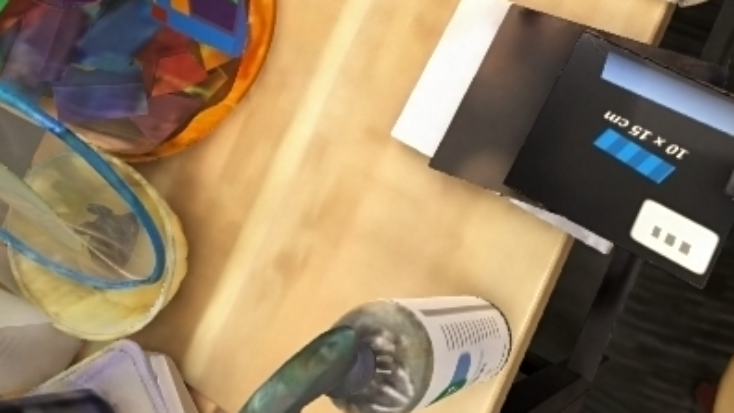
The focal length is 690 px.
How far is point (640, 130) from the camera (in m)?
0.503
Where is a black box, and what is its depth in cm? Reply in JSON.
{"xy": [653, 162], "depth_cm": 49.7}
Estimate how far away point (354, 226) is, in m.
0.625
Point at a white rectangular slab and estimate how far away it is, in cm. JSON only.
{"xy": [460, 56], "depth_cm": 59.9}
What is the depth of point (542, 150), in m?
0.523
